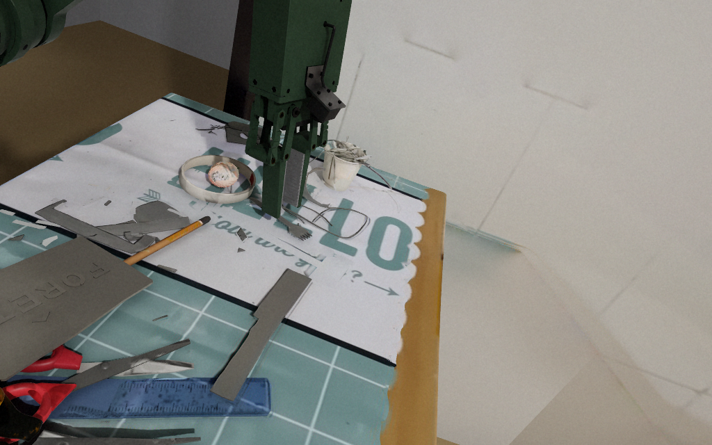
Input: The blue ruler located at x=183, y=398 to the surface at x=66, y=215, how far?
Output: 23.0 cm
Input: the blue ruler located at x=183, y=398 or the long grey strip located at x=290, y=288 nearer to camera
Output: the blue ruler
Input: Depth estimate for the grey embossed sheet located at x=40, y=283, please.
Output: 35.5 cm
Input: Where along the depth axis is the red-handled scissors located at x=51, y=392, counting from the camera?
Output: 29.1 cm
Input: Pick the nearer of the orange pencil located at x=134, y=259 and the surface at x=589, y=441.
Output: the orange pencil located at x=134, y=259
